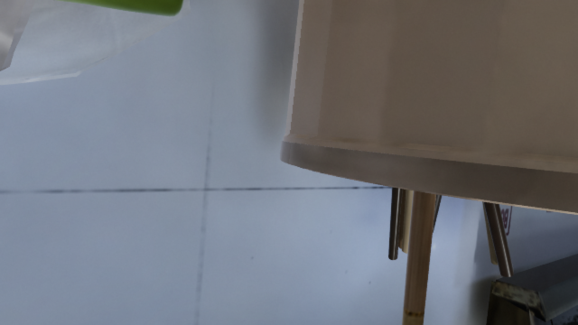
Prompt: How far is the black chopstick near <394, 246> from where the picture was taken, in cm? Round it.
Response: Somewhere near 22 centimetres.

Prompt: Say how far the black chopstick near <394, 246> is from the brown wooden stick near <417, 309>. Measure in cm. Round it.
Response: Somewhere around 6 centimetres.

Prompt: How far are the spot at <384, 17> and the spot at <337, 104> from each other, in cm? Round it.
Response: Just about 2 centimetres.

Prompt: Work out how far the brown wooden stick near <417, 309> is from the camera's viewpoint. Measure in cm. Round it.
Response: 16 centimetres from the camera.

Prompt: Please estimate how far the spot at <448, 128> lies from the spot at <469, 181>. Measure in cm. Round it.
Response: Straight line: 1 centimetre.

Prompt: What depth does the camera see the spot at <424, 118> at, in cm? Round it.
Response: Approximately 8 centimetres.

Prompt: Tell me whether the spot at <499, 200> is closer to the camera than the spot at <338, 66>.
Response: Yes.

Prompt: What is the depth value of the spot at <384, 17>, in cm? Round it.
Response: I'd estimate 8 centimetres.

